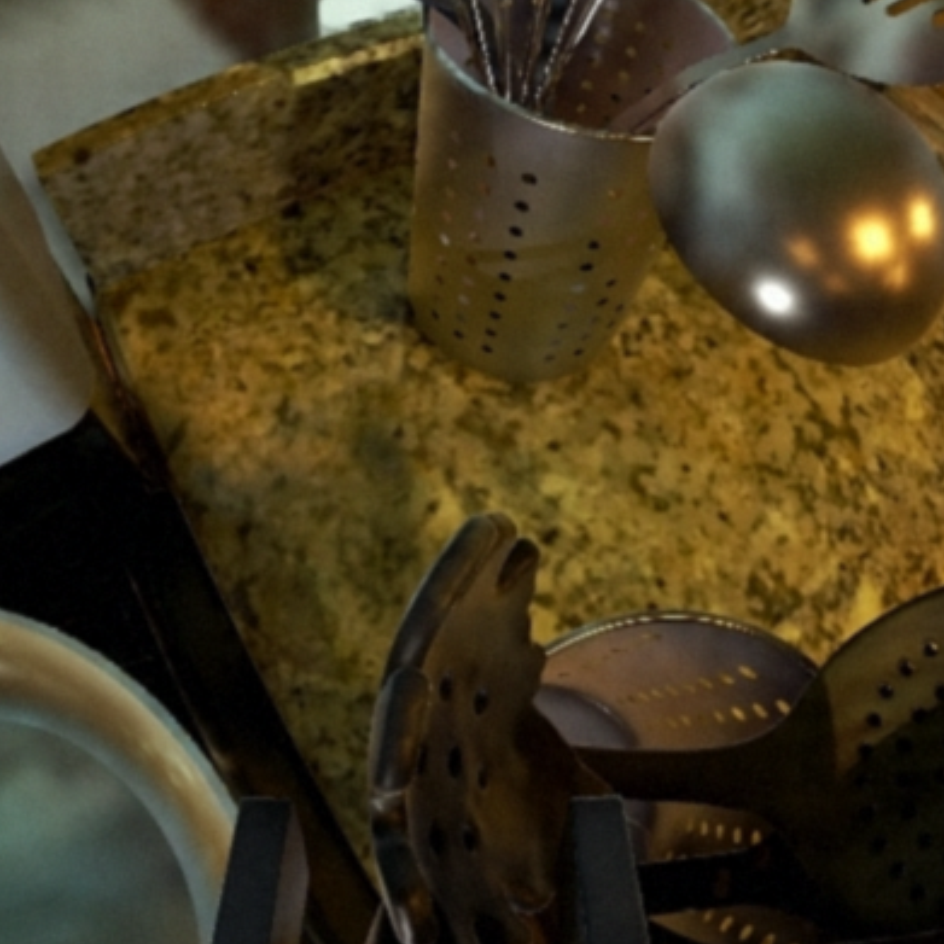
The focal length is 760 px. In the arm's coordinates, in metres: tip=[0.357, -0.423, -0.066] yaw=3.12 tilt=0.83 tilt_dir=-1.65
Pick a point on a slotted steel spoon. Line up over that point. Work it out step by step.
Slotted steel spoon: at (851, 49)
Spot straight below the gripper: (426, 827)
Gap right in the image ~ 0.127 m
Gap up in the image ~ 0.201 m
Image right, in the arm's axes = (cos(yaw), sin(yaw)) = (cos(3.12), sin(3.12)) = (-1.000, 0.022)
Image up, in the arm's axes = (-sin(yaw), cos(yaw)) = (-0.022, -1.000)
Move = gap right * image right + gap up * image up = 0.127 * (-1.000, 0.022) + 0.201 * (-0.022, -1.000) = (-0.131, -0.198) m
New position = tip + move = (0.357, -0.423) + (-0.131, -0.198) = (0.226, -0.621) m
Distance to move = sqrt((-0.131)**2 + (-0.198)**2) = 0.237 m
Already lined up (within 0.02 m)? 0.237 >= 0.02, so no
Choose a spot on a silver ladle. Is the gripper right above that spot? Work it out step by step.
Silver ladle: at (810, 196)
Spot straight below the gripper: (426, 827)
Gap right in the image ~ 0.082 m
Gap up in the image ~ 0.123 m
Image right, in the arm's axes = (cos(yaw), sin(yaw)) = (cos(3.12), sin(3.12)) = (-1.000, 0.022)
Image up, in the arm's axes = (-sin(yaw), cos(yaw)) = (-0.022, -1.000)
Move = gap right * image right + gap up * image up = 0.082 * (-1.000, 0.022) + 0.123 * (-0.022, -1.000) = (-0.085, -0.121) m
New position = tip + move = (0.357, -0.423) + (-0.085, -0.121) = (0.272, -0.544) m
Distance to move = sqrt((-0.085)**2 + (-0.121)**2) = 0.148 m
Lined up (within 0.02 m)? 0.148 >= 0.02, so no
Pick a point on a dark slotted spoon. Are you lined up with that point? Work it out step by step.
Dark slotted spoon: at (829, 834)
Spot straight below the gripper: (426, 827)
Gap right in the image ~ 0.094 m
Gap up in the image ~ -0.012 m
Image right, in the arm's axes = (cos(yaw), sin(yaw)) = (cos(3.12), sin(3.12)) = (-1.000, 0.022)
Image up, in the arm's axes = (-sin(yaw), cos(yaw)) = (-0.022, -1.000)
Move = gap right * image right + gap up * image up = 0.094 * (-1.000, 0.022) + (-0.012) * (-0.022, -1.000) = (-0.094, 0.014) m
New position = tip + move = (0.357, -0.423) + (-0.094, 0.014) = (0.263, -0.409) m
Distance to move = sqrt((-0.094)**2 + 0.014**2) = 0.095 m
Lined up (within 0.02 m)? 0.095 >= 0.02, so no
